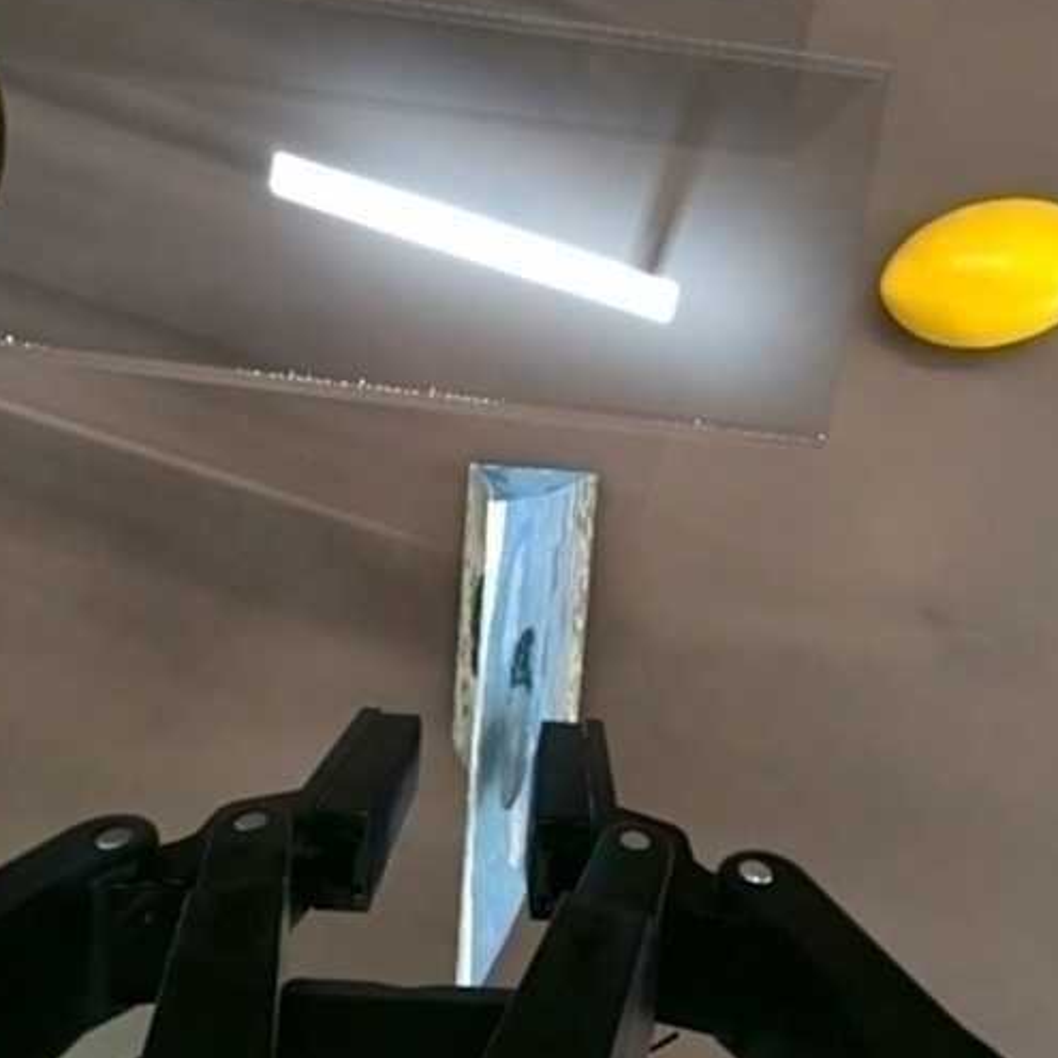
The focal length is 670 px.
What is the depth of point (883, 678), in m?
0.308
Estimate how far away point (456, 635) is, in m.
0.304
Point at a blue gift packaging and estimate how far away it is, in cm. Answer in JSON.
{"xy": [541, 638], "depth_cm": 19.0}
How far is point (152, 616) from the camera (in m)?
0.301
